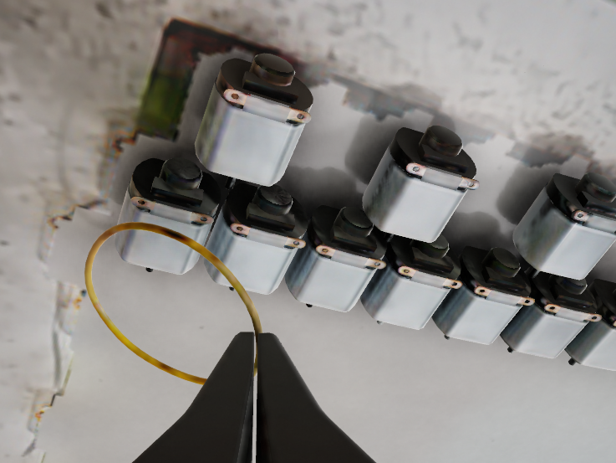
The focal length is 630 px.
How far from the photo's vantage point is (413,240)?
0.487 feet

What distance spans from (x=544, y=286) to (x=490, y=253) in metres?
0.018

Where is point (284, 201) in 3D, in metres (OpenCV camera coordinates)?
(-0.005, -0.007, 0.135)

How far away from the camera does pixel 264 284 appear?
14.3 cm

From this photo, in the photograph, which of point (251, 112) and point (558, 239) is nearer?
point (251, 112)

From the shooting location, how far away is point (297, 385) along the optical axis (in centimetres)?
9.1

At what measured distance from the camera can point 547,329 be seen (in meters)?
0.158

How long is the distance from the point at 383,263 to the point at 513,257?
36 millimetres

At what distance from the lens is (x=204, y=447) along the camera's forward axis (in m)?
0.072

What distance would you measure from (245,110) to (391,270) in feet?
0.174

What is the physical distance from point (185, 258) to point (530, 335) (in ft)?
0.287

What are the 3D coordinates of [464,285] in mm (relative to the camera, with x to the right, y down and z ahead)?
(37, 13, 151)

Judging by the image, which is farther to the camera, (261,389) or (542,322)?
(542,322)

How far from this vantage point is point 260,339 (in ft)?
0.361

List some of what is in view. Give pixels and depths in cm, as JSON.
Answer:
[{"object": "yellow rubber band", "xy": [98, 306], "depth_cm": 13.6}, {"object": "small motor", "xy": [585, 231], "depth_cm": 13.9}]

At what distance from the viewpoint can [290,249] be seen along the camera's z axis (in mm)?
137

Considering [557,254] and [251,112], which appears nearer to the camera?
[251,112]

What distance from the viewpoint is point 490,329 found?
6.20 inches
